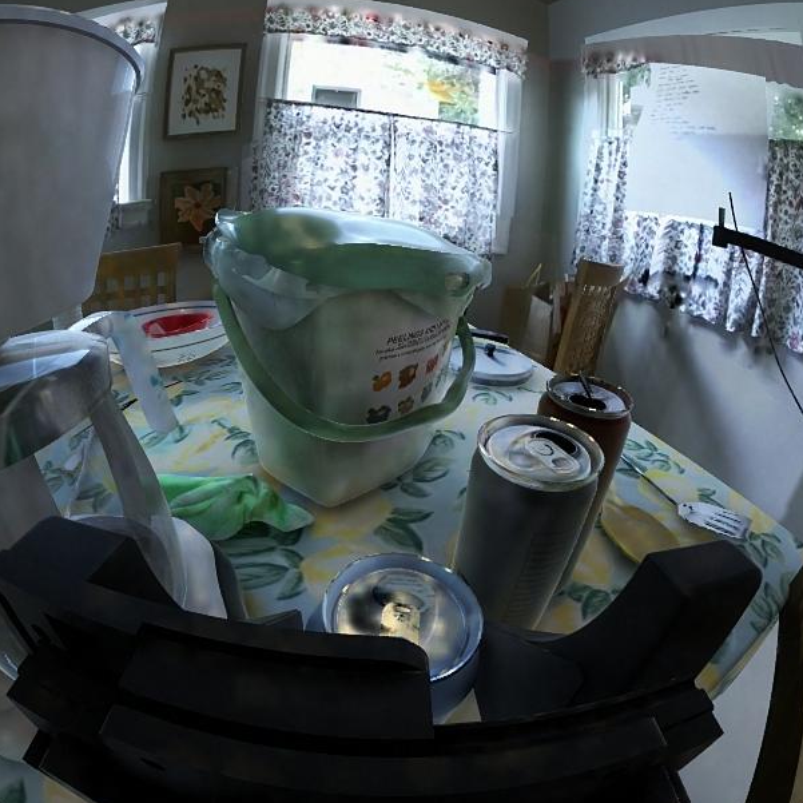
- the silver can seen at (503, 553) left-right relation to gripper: Right.
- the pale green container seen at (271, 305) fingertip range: 18.4cm.
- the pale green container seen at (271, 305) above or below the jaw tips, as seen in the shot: Above.
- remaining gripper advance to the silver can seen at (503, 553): 1.9cm.
